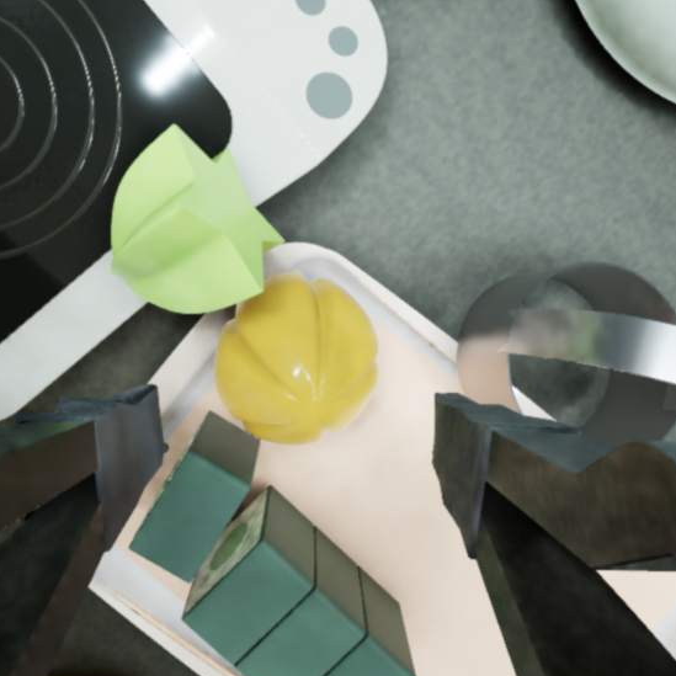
If you measured straight from the steel biscuit cutter at x=660, y=370 to the green sushi slice at x=251, y=578 with a ruler, what would you get, in meters? No need to be exact.
0.12
distance from camera to the green sushi slice at x=251, y=578, in meters? No need to be exact.
0.18
Compute the norm of the vector from the point at x=208, y=642 to the point at x=493, y=623. [meters] No need to be exact.
0.11
